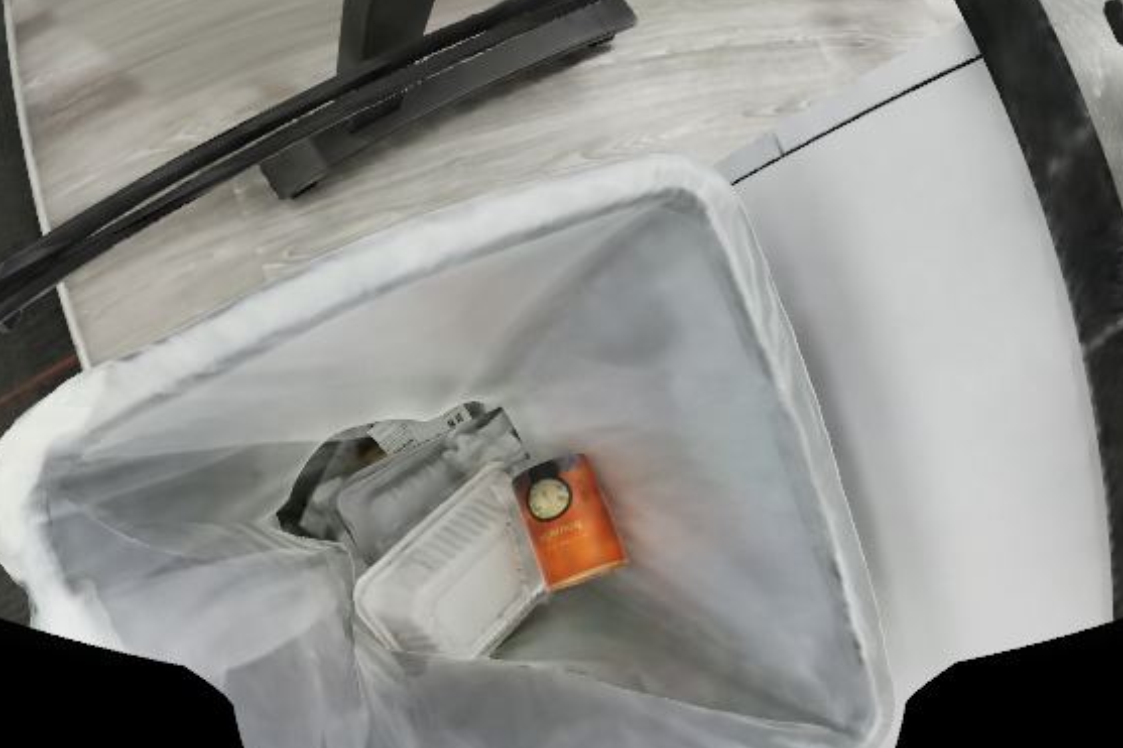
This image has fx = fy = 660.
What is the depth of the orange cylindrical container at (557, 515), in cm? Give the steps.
Physical size ≈ 7.4 cm
Edge pixels: (528, 534), (607, 506)
Apparent size = √((607 − 528)² + (534 − 506)²) = 84 px
Distance from the camera = focal length × physical size / apparent size = 660 × 7.4 / 84 = 58.1 cm
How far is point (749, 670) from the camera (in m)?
0.468
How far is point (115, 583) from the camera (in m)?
0.244
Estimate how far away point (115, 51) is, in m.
0.732
